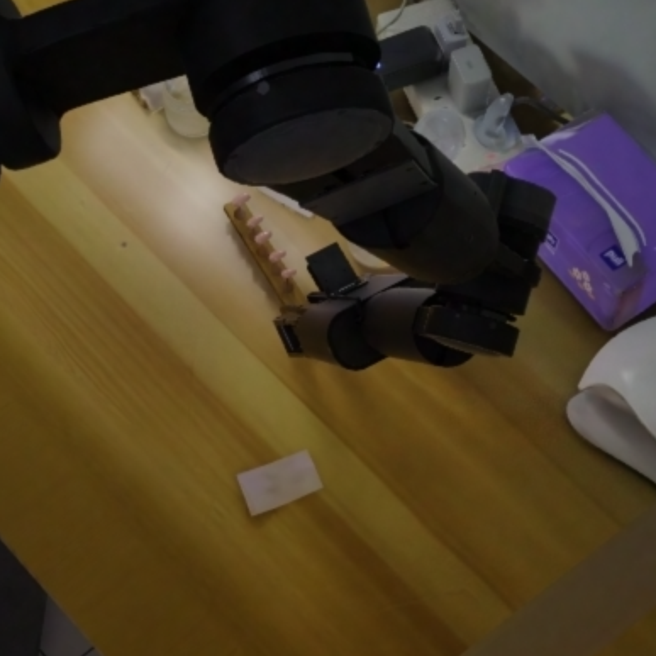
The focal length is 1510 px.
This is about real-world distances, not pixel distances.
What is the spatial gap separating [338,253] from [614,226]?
24.0 centimetres

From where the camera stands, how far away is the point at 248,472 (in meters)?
1.18

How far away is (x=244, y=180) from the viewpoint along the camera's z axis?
0.62 metres

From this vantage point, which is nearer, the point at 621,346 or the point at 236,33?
the point at 236,33

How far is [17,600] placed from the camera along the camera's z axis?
187.1 centimetres

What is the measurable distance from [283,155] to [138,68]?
0.08 m

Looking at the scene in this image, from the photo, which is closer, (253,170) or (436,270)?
(253,170)

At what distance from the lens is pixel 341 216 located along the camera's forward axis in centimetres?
69.8

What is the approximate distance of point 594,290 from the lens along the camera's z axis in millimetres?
1228

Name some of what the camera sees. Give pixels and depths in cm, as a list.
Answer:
- white charger block [466, 85]: 129.1 cm
- white paper rectangle [256, 489]: 117.2 cm

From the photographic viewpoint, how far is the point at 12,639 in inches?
72.67

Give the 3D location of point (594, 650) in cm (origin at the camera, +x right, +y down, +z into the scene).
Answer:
(18.7, 22.5, 104.1)

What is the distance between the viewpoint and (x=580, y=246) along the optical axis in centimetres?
122.0

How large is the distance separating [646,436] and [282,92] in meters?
0.70

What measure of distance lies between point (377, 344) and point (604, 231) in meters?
0.30

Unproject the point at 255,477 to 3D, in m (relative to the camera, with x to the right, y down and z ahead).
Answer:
(-0.057, 0.117, 1.179)

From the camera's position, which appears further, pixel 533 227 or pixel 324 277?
pixel 324 277

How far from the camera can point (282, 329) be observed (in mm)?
1153
